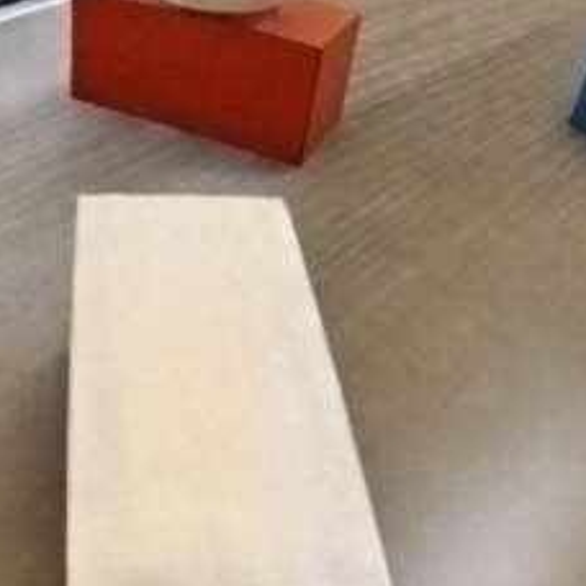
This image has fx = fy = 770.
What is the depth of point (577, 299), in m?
0.144
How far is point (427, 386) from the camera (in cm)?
12.3
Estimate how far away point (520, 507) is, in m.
0.108
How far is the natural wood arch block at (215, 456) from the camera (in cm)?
7.6
